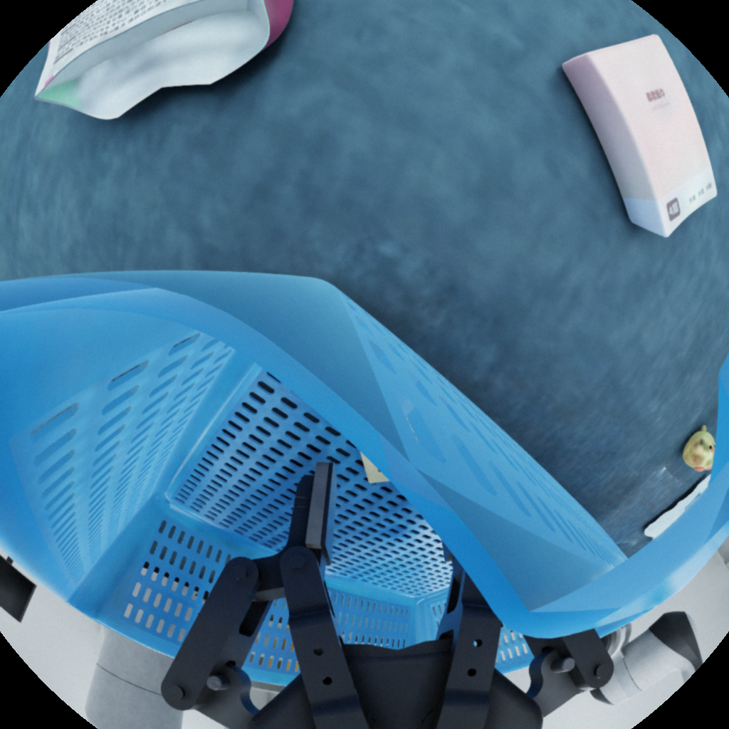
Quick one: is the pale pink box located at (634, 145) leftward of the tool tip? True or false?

False

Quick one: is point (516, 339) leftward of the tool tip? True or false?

False

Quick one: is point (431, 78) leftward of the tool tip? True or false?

False

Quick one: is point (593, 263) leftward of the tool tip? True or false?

False

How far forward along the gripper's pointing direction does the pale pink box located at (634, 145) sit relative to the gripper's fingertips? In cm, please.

About 2 centimeters

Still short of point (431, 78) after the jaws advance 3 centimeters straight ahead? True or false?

True

